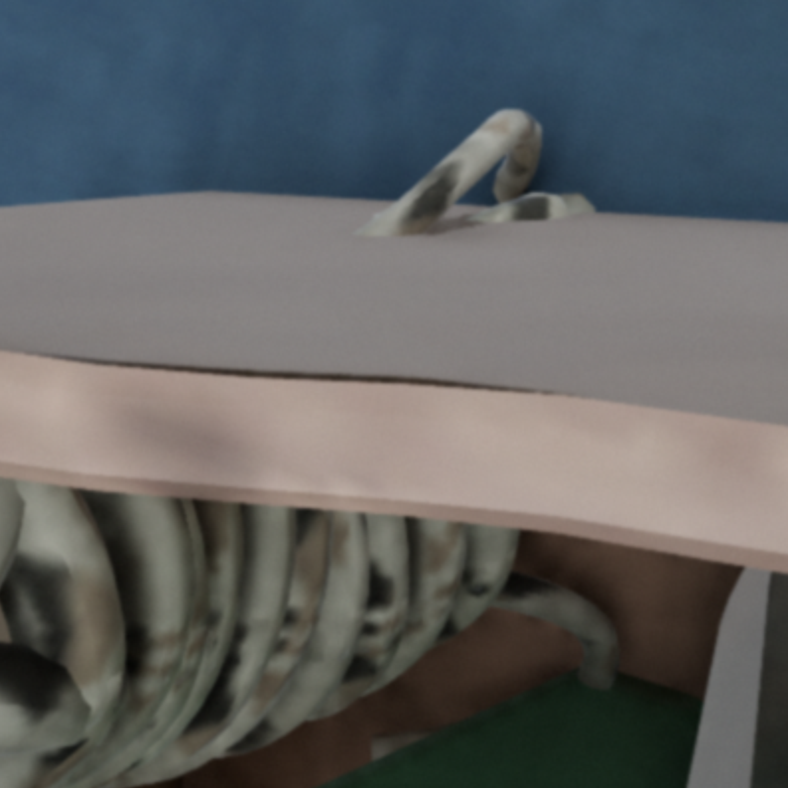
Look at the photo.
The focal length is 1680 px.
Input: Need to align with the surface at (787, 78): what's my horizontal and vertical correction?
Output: 1.8 inches right and 0.2 inches up
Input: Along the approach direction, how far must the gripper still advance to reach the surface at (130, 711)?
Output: around 0.7 inches
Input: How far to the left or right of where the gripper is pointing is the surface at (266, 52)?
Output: 0.6 inches left
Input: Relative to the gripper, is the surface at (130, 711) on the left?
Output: yes
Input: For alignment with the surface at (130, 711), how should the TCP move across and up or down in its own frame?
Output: 0.5 inches left and 0.4 inches down
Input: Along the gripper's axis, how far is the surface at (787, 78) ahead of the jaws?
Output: around 4.4 inches
